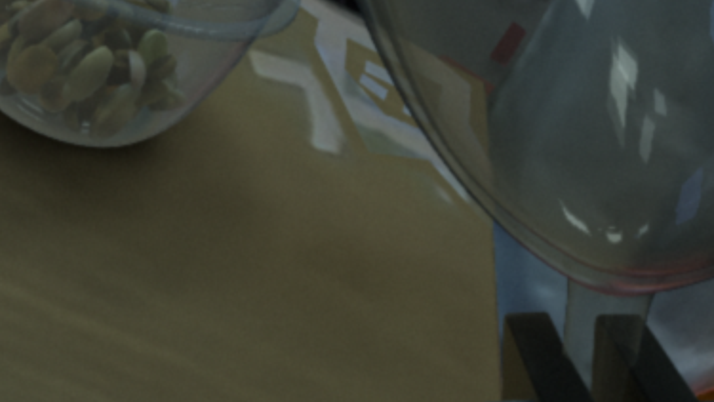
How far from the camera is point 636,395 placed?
5.53 inches

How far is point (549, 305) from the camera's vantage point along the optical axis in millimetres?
532

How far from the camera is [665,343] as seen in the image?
21.40 inches

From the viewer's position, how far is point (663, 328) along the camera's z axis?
1.773 ft

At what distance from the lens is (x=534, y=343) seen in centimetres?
15.2

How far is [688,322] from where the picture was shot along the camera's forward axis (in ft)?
1.791

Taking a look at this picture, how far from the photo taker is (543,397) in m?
0.135

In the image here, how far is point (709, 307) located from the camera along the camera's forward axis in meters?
0.550
